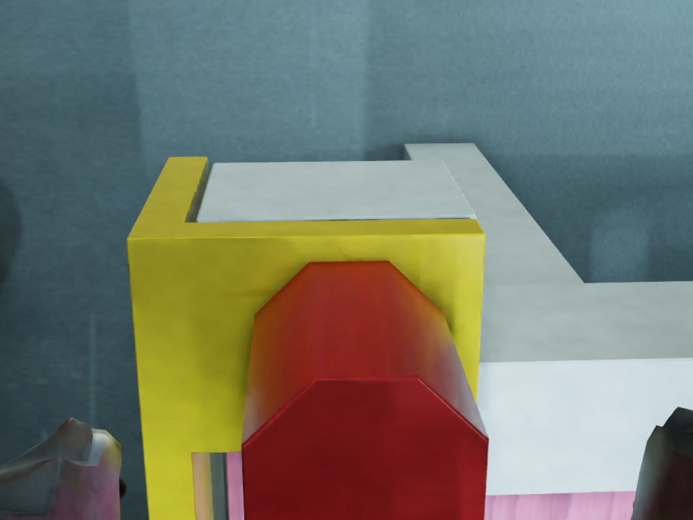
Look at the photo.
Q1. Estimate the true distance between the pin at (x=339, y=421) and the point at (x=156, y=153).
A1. Taking depth into account, the pin at (x=339, y=421) and the point at (x=156, y=153) are 17.3 centimetres apart.

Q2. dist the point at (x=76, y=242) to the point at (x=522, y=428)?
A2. A straight line from the point at (x=76, y=242) to the point at (x=522, y=428) would be 15.7 centimetres long.

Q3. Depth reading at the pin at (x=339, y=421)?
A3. The pin at (x=339, y=421) appears at a camera distance of 8.5 centimetres.

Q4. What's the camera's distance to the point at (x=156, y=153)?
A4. Along the camera's viewing axis, the point at (x=156, y=153) is 24.6 centimetres out.

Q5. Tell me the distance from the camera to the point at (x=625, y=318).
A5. Seen from the camera, the point at (x=625, y=318) lies at a depth of 13.9 centimetres.

